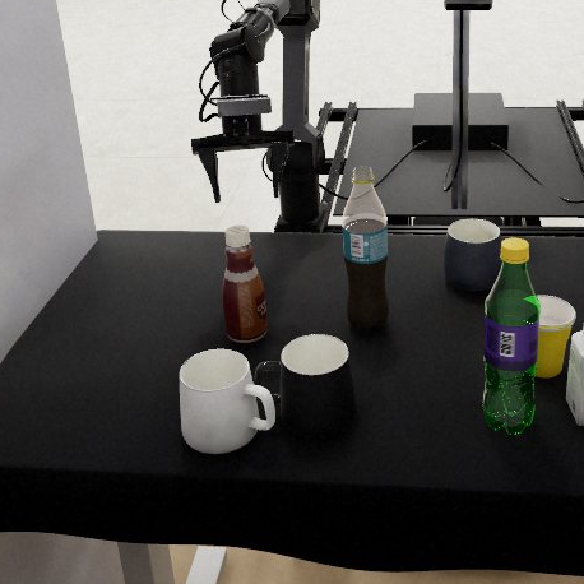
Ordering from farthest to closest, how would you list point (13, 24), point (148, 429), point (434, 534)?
point (13, 24), point (148, 429), point (434, 534)

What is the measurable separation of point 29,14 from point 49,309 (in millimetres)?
447

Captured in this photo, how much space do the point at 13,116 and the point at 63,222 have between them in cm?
22.9

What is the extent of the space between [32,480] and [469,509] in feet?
1.669

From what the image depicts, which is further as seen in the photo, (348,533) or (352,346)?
(352,346)

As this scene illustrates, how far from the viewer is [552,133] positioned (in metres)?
2.020

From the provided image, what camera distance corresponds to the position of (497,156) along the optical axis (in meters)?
1.922

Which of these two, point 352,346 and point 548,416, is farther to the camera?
point 352,346

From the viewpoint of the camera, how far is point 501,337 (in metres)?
0.976

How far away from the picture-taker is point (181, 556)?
194.2 centimetres

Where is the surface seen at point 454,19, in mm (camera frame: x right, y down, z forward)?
(295, -494, 1508)

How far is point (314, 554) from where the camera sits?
1.071 metres

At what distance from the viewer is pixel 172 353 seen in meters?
1.250

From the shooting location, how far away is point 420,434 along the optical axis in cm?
106.6

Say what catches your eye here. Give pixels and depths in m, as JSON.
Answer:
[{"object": "orange brown coffee bottle", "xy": [241, 283], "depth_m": 1.207}, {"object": "cola", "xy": [371, 302], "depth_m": 1.226}, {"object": "green soda bottle", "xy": [515, 366], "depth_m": 0.990}, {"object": "white cup", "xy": [213, 375], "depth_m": 1.112}]

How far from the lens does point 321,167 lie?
5.142ft

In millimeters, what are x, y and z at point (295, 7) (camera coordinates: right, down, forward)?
(5, -472, 1387)

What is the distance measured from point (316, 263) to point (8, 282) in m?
0.474
